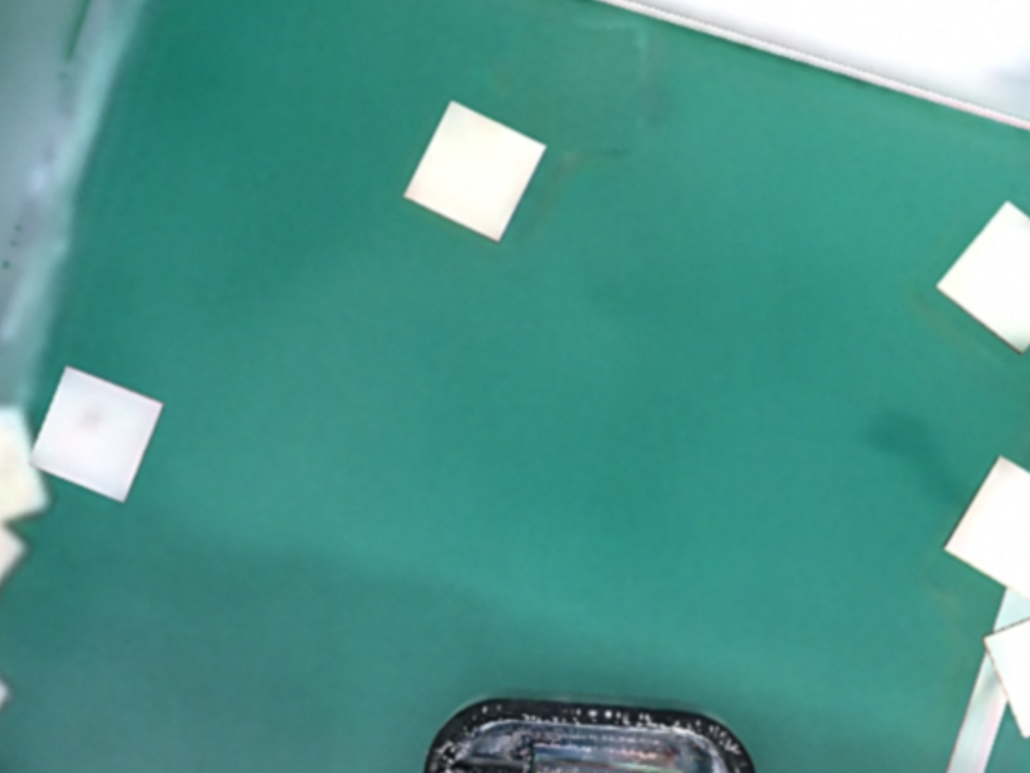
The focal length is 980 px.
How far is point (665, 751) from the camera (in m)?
0.117
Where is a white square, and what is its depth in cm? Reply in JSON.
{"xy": [92, 454], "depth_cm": 14.2}
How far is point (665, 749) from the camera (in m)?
0.117
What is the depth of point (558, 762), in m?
0.115
